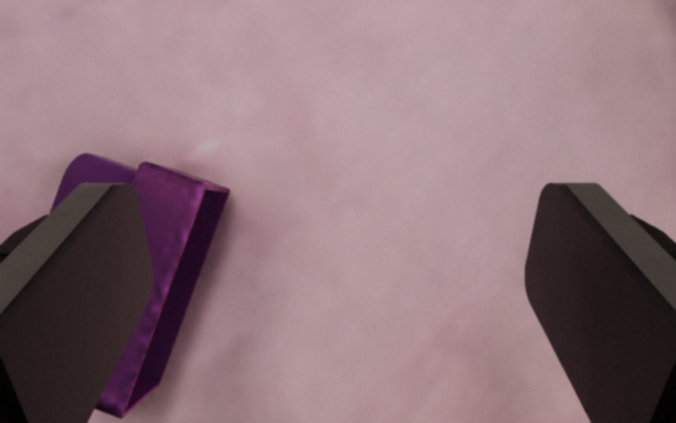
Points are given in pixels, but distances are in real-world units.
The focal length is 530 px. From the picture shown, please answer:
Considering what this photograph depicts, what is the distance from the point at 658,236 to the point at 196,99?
132mm

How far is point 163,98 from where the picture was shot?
0.538ft

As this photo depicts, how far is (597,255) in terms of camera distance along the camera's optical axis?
6.6 centimetres

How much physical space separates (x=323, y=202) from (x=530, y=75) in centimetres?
7.4

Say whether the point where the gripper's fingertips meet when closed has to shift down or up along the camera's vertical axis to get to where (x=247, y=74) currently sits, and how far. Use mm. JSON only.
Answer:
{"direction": "up", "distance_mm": 46}

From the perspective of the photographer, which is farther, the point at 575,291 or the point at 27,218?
the point at 27,218

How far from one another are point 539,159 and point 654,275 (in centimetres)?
10.9

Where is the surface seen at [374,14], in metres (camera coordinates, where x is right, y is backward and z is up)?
(0.011, -0.163, 0.061)

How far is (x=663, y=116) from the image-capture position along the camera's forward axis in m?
0.161

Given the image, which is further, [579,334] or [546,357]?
[546,357]

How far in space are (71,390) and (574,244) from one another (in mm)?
67

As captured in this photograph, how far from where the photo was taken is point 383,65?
163 millimetres

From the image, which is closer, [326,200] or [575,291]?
[575,291]

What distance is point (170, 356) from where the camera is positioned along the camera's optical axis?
0.537ft

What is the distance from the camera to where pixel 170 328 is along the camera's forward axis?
16.2cm

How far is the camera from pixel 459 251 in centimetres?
16.2

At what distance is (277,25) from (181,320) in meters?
0.095

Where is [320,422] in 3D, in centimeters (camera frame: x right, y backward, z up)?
(-0.5, -16.2, -6.5)

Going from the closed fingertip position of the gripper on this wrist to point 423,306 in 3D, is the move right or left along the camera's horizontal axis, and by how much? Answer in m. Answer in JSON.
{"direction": "right", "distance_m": 0.026}

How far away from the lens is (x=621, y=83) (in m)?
0.161

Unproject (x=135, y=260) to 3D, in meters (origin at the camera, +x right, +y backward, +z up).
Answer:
(-0.032, -0.084, -0.008)

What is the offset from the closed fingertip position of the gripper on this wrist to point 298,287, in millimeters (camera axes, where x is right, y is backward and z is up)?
(-12, -76, -19)

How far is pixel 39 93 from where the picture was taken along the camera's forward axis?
0.542 ft

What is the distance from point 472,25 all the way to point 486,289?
0.265ft

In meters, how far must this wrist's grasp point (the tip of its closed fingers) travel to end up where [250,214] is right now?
0.081
